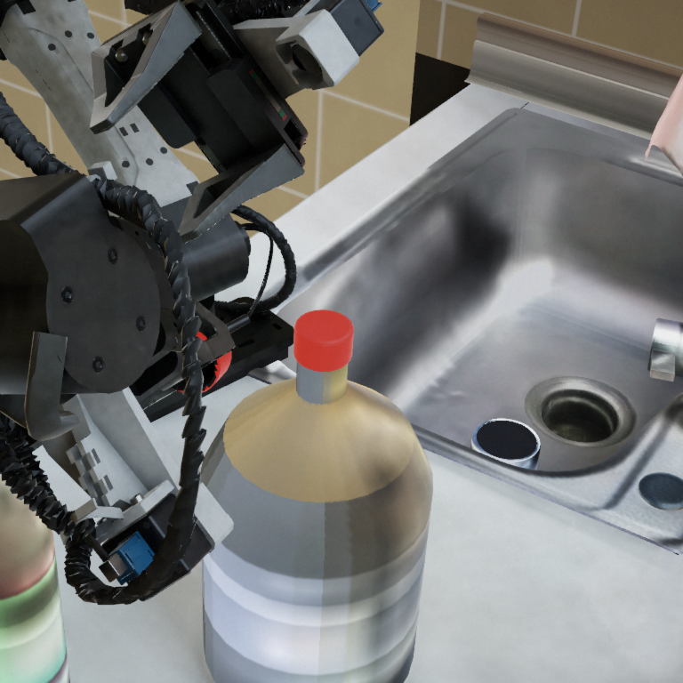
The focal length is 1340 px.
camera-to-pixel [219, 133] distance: 0.75 m
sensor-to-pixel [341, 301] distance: 1.25 m
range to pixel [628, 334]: 1.47 m
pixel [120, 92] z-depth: 0.68 m
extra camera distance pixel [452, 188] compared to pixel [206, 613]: 0.54 m
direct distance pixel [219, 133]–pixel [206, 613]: 0.29 m
